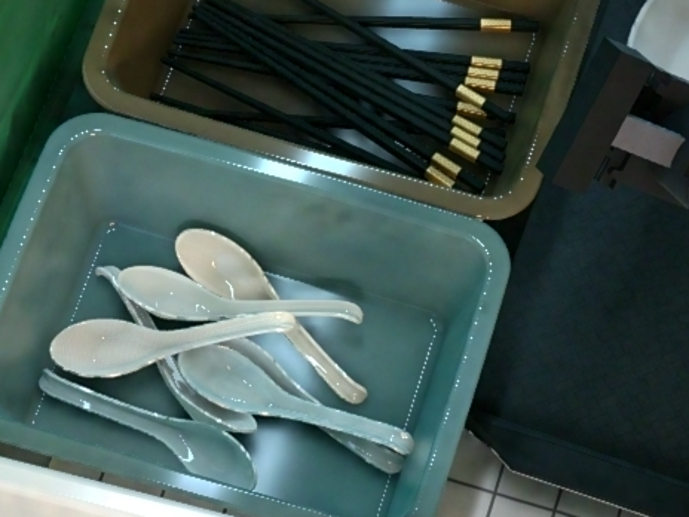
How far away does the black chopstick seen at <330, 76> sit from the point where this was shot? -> 1.82m
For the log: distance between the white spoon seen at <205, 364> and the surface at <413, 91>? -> 0.25m
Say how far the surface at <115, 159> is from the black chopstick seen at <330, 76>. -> 0.17m
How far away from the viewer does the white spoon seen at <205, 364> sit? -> 1.72m
